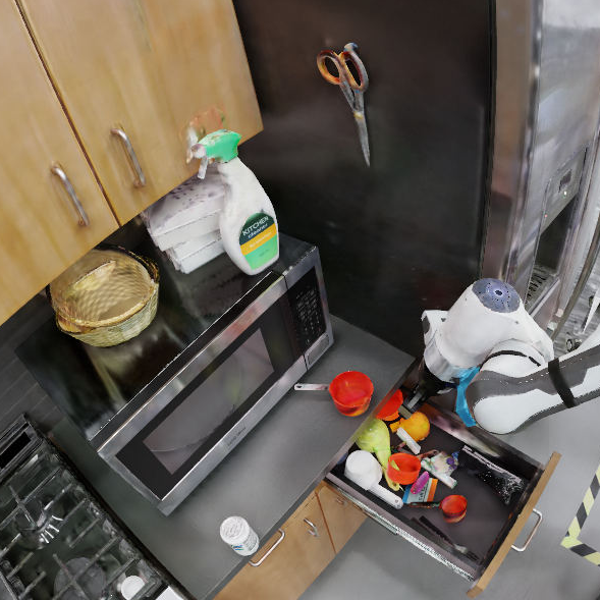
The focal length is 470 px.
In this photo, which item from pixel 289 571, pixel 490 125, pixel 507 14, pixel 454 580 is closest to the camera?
pixel 507 14

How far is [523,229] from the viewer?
66.8 cm

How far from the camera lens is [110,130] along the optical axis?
2.071ft

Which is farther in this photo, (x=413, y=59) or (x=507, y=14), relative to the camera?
(x=413, y=59)

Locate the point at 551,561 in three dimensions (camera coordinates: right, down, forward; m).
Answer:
(0.931, 0.908, 1.355)

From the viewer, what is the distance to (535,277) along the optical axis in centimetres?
100.6

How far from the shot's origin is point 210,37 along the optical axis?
694 mm

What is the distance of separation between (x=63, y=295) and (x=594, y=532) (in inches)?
73.73

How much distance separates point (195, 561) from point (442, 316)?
2.124 ft

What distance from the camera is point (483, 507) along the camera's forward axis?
914 millimetres

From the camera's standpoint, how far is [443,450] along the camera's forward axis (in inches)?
40.50

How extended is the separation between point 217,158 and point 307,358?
48.9 cm

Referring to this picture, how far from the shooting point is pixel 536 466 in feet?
2.910

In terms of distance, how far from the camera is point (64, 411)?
0.712 meters

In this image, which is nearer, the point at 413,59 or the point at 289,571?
the point at 413,59

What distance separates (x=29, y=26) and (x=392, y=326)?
35.37 inches

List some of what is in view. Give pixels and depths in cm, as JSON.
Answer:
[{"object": "woven basket", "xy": [100, 304], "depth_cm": 85.5}, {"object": "cabinet door", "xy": [252, 596], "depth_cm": 101.5}]

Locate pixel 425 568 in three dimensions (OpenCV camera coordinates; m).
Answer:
(0.458, 0.931, 1.437)
